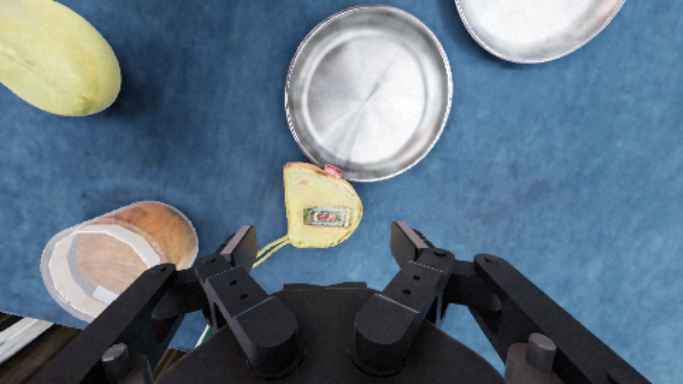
### Does pixel (157, 84) lie left or right of the jaws?
(1) left
(2) right
(1) left

### Does the metal plate at (386, 60) lie left or right of the jaws?
(1) left
(2) right
(2) right

### Does the clear round jar at (169, 224) lie left or right of the jaws?
(1) left
(2) right
(1) left

### Does the yellow pear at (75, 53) lie left or right of the jaws?
(1) right
(2) left
(2) left

### Does pixel (604, 180) lie left or right of the jaws?
(1) left
(2) right
(2) right

### Lateral shift needed to align the end effector with the yellow wedge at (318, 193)?
left 0.004 m

### What vertical offset, in the gripper frame, lies between pixel (604, 180) and the gripper's approach axis?
up 0.020 m

### Homework: given the wrist camera view, must the robot's hand move up or down to point directly at the yellow pear?
(1) down
(2) up
(2) up

